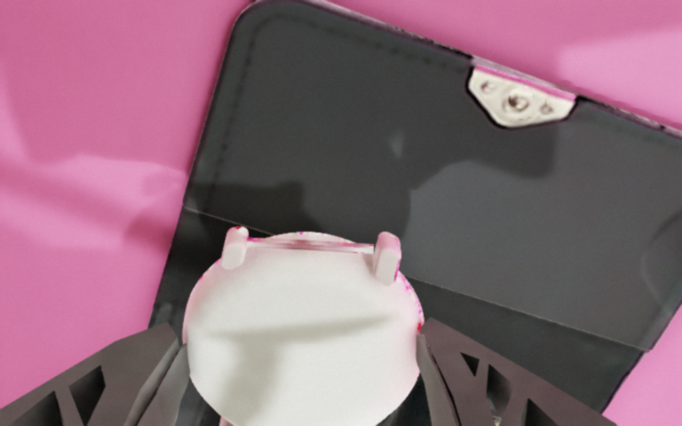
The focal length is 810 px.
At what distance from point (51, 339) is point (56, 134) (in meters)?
0.052

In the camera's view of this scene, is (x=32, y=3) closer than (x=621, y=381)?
Yes

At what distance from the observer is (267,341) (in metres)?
0.133

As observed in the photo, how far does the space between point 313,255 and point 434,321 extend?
2.5cm

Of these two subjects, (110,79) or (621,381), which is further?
(621,381)

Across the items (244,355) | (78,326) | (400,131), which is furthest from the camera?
(78,326)

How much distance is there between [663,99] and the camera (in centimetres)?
15.5

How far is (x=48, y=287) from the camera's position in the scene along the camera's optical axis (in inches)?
6.94

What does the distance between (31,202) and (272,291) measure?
0.218ft

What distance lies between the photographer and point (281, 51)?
5.77 inches

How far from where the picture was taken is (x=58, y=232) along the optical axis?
0.556ft

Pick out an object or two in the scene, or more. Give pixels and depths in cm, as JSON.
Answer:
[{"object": "white watch case", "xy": [285, 296], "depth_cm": 12.8}]

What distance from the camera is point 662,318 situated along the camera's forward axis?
0.176m

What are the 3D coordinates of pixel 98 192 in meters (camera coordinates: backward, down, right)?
(-0.165, -0.004, -0.049)

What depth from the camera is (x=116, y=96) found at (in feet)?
0.507

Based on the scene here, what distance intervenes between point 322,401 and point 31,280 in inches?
2.98

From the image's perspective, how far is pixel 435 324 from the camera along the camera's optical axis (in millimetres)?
136

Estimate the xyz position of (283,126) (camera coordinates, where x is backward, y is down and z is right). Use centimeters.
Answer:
(-15.4, -1.6, -1.1)
